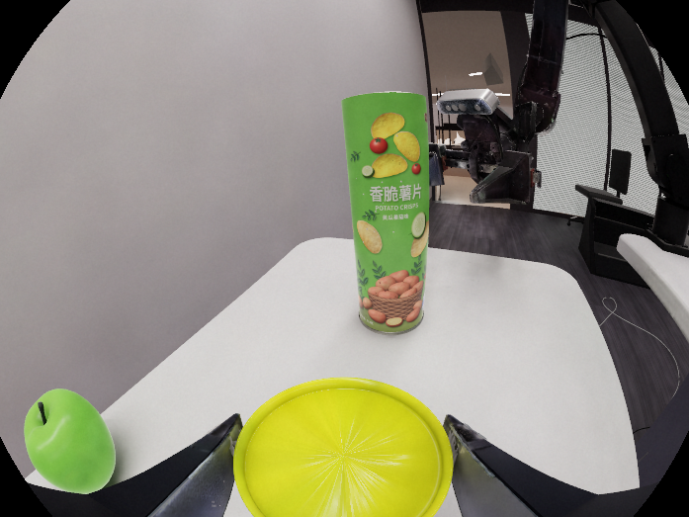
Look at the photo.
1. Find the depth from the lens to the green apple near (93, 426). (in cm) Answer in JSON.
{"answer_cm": 9.2}
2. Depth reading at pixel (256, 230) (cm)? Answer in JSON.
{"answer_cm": 76.0}
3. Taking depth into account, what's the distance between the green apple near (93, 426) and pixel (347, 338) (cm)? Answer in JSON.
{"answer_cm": 23.2}
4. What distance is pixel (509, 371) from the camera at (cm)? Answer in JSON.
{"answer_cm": 17.7}
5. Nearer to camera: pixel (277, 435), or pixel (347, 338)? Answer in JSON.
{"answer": "pixel (277, 435)"}
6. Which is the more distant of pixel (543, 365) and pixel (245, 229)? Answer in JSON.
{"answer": "pixel (245, 229)"}
